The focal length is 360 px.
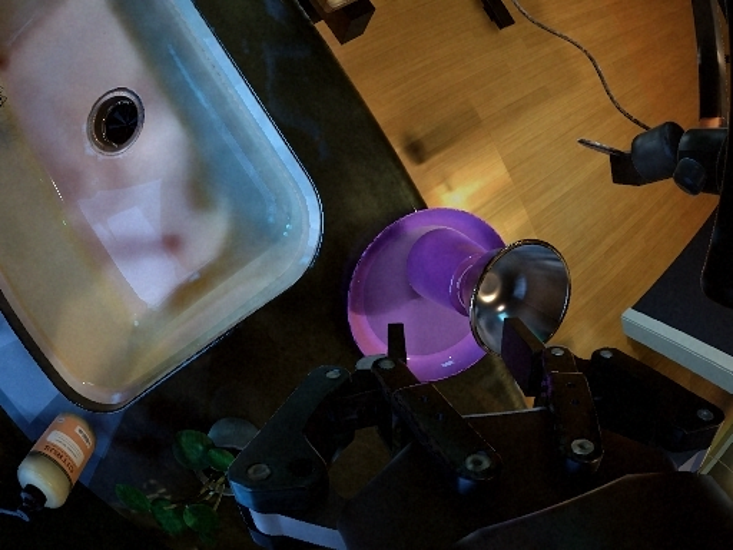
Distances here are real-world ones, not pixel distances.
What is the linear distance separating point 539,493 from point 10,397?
0.599m

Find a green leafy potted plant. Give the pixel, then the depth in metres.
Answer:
(196,457), 0.289 metres

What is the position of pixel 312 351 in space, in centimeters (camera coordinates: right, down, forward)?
(-5.7, 8.2, 38.0)

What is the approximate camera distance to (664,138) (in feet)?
0.475

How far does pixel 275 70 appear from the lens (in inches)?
11.92

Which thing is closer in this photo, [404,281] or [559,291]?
[559,291]

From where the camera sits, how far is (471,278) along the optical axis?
261mm

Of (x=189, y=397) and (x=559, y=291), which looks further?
(x=189, y=397)

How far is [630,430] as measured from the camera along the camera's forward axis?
0.307 ft

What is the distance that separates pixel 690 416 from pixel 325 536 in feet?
0.339

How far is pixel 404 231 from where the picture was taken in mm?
367

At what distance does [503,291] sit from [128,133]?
639mm

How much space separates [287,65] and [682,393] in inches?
14.64

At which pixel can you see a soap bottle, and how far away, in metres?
[62,467], 0.257 metres

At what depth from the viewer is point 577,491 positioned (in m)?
0.060

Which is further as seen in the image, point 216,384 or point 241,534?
point 241,534

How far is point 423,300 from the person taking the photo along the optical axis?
39.0 cm

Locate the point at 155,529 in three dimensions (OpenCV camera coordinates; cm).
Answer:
(-33.1, 39.8, 40.2)

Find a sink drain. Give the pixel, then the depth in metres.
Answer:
(119, 113), 0.497 metres

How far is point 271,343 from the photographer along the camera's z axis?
0.368m
